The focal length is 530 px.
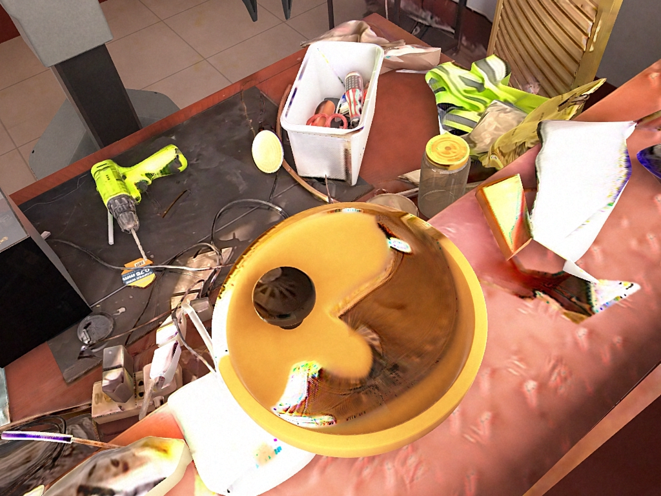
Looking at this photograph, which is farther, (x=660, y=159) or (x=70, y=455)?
(x=70, y=455)

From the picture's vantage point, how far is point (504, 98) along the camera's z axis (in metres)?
1.043

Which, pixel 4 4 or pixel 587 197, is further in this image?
pixel 4 4

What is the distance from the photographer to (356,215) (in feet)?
1.902

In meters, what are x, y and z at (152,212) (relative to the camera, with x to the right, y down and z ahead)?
(-0.328, -0.065, 0.977)

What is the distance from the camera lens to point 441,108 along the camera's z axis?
103.9 centimetres

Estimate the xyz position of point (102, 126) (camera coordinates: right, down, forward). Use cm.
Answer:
(-57.8, -30.8, 134.6)

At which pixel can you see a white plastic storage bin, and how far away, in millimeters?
(328, 66), 1044 millimeters

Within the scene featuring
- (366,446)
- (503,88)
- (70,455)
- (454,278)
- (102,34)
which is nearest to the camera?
(366,446)

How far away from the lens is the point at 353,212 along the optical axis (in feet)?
1.895

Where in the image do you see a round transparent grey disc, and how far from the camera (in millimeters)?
(91,334), 828 millimeters

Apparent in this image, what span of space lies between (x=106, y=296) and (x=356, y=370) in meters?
0.523

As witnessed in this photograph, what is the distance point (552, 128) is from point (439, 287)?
318mm

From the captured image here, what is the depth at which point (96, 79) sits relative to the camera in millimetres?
1262

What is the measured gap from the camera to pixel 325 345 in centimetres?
55.2

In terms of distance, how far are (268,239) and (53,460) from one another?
1.382 ft

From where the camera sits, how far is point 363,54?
1011 millimetres

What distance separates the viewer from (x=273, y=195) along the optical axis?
3.225ft

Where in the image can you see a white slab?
[578,190]

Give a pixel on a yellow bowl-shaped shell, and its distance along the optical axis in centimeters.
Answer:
[396,266], 59.3 centimeters

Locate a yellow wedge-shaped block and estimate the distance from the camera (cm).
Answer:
(501, 214), 62.7 cm

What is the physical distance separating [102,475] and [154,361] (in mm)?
229
